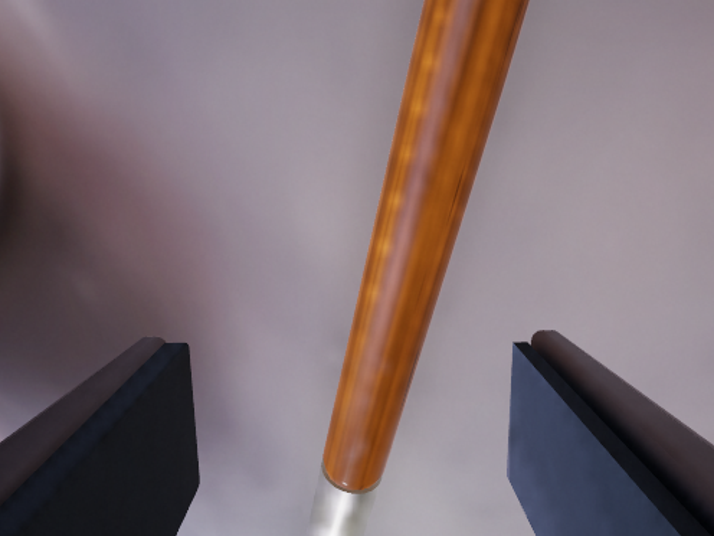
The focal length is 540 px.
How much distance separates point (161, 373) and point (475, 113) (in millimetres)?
82

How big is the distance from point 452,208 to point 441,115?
21mm

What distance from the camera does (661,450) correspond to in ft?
0.143

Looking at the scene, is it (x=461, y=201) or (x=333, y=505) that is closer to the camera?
(x=461, y=201)

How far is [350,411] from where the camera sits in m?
0.149

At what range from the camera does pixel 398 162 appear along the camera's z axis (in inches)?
4.77

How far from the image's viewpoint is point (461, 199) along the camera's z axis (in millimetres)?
123

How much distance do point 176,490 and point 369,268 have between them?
7.7cm

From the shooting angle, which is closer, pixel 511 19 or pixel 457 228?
pixel 511 19

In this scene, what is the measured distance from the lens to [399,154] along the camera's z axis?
0.396ft

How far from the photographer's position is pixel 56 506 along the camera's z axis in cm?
4.0

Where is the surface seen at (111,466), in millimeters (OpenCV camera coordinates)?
(-22, 18, 49)

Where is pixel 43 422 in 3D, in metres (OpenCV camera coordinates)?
(-0.028, 0.014, 0.049)

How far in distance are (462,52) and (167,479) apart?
0.299 feet

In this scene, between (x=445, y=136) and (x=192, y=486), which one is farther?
(x=445, y=136)

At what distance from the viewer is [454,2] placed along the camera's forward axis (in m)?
0.104

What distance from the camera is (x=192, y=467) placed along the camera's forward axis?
0.240ft
